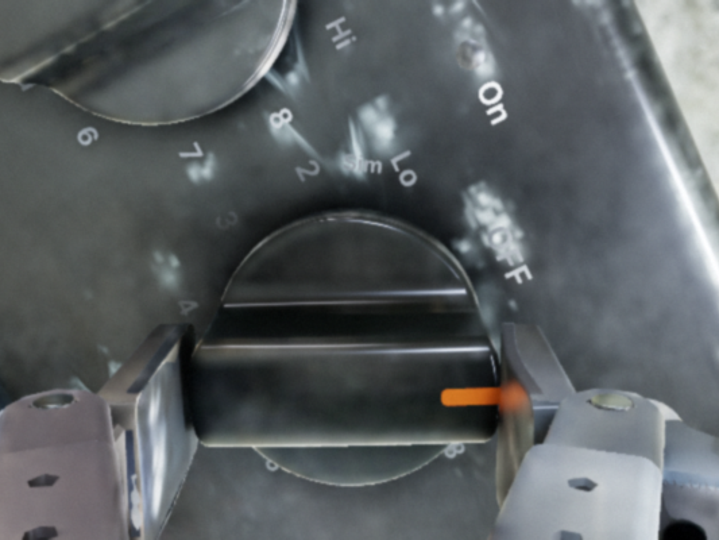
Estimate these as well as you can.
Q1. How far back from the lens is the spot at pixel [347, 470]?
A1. 15.2 centimetres.

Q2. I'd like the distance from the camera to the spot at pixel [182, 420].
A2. Its depth is about 13.0 centimetres.

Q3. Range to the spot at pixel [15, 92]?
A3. Approximately 15.6 centimetres.

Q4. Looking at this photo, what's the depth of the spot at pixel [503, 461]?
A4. It's 12.2 centimetres away.

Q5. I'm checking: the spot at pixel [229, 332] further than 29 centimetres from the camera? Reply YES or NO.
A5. NO

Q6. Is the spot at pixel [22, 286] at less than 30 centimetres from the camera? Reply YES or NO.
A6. YES

